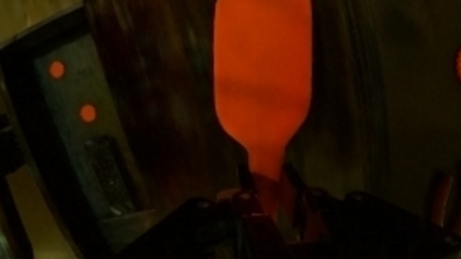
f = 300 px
What's the tool-frame vertical offset between the gripper's line and the black remote control at (121, 193), in mm? Use signs: + is up.
Answer: -189
Is the gripper currently to the right of the black remote control at (121, 193), so that it must move left?
Answer: yes
how far ahead along the gripper direction is the black remote control at (121, 193)
Report lengths in mm.
Answer: 345
